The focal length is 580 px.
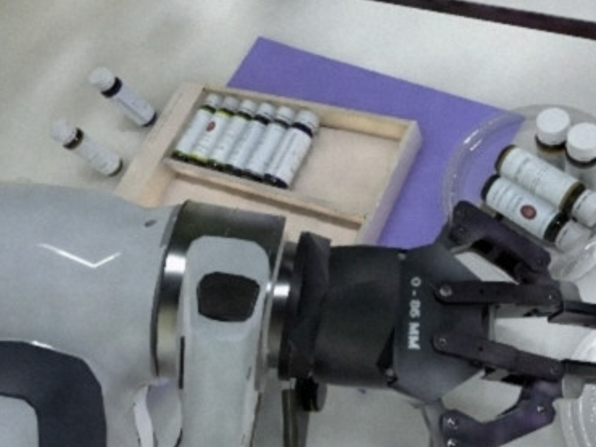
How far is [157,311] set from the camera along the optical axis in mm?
254

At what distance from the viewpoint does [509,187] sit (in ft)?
1.289

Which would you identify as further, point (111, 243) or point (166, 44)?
point (166, 44)

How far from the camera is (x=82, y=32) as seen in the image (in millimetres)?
838

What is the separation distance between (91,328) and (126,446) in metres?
0.062

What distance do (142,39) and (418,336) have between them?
619 mm

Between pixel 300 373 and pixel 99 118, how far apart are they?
0.551 metres

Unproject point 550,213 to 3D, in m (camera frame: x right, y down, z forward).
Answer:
(0.169, -0.007, 0.372)

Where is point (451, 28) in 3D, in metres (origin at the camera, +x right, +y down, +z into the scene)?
(0.147, -0.187, 0.542)

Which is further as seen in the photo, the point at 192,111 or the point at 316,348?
the point at 192,111

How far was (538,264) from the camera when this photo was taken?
0.292 m

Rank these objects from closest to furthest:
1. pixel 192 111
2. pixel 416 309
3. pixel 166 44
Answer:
1. pixel 416 309
2. pixel 192 111
3. pixel 166 44

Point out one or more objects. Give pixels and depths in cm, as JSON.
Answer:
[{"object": "white bottle", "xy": [218, 151], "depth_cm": 57.3}]

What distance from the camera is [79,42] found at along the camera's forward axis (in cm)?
83.1

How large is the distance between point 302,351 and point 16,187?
0.150 metres

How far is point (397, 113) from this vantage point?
52.6cm

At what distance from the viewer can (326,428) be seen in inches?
16.97

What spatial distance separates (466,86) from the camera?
0.505 metres
